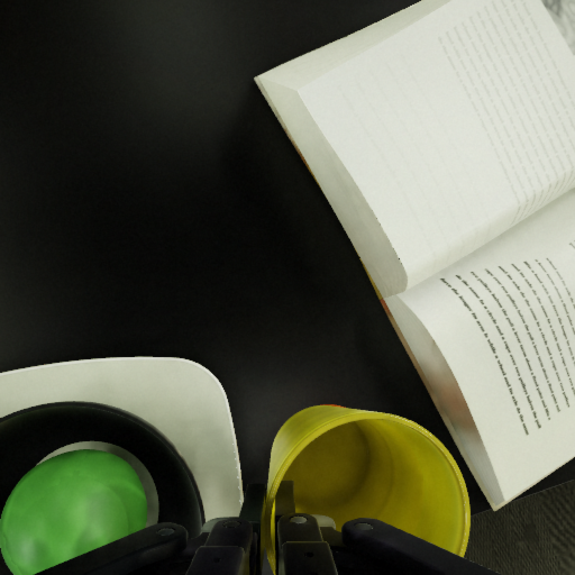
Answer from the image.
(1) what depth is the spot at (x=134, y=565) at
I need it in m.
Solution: 0.123 meters
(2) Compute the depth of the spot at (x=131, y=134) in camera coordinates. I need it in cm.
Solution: 35.5 centimeters
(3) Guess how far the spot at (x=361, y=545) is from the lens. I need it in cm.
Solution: 12.9 centimeters
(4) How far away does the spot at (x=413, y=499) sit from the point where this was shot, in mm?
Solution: 212 millimeters
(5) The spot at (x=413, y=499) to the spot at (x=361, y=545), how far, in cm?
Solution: 9.4 centimeters
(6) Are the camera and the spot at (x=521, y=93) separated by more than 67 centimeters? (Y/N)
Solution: N
